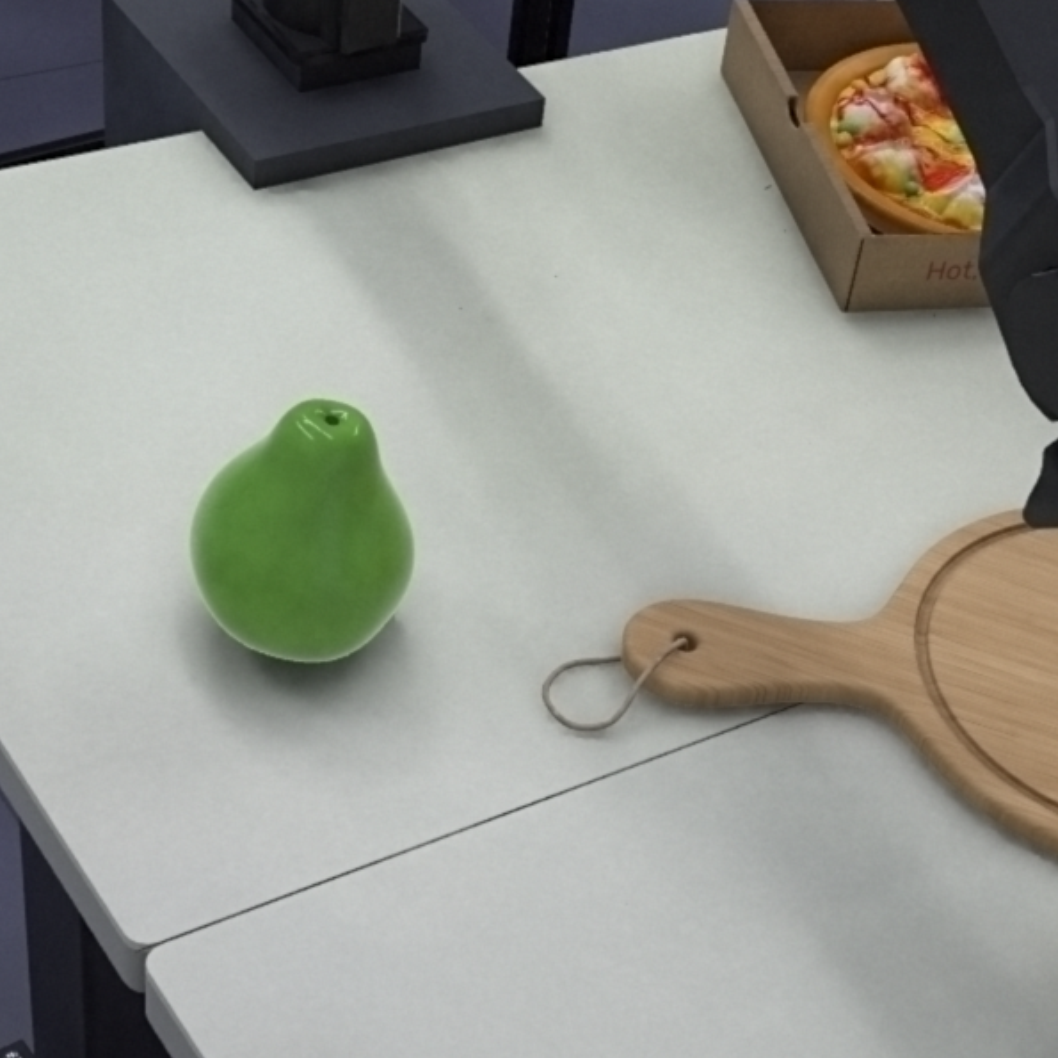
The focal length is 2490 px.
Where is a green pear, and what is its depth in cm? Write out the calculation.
Position in the image: (258, 564)
Edge pixels: (236, 455), (382, 625)
Size in the image = sqrt((382 - 236)**2 + (625 - 455)**2) = 224 px
Actual size ~ 7.3 cm
Distance = focal length * actual size / size in the image = 2490 * 7.3 / 224 = 81.1 cm
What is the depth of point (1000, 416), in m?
1.013
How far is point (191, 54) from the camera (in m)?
1.057
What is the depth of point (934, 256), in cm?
103.3
